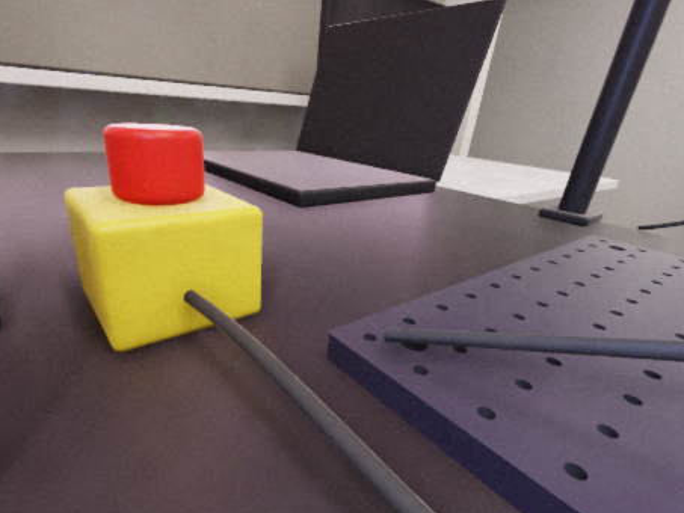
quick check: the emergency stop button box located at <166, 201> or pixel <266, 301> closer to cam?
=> emergency stop button box located at <166, 201>
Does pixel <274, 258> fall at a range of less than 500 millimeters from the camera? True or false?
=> True.
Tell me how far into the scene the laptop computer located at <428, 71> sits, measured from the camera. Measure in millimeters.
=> 584
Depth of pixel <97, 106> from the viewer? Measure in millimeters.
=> 954
